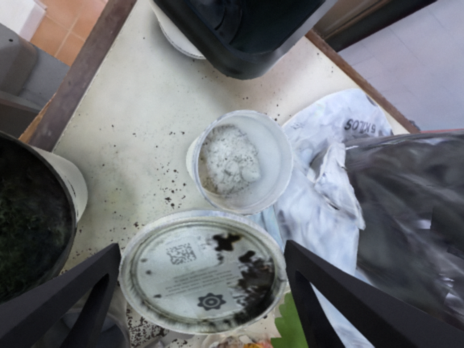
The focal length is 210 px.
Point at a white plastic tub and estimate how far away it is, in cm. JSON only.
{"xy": [239, 163], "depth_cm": 23.6}
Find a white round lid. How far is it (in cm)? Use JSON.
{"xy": [209, 267], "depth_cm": 11.6}
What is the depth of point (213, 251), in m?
0.11
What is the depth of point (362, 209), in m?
0.20
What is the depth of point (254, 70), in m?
0.13
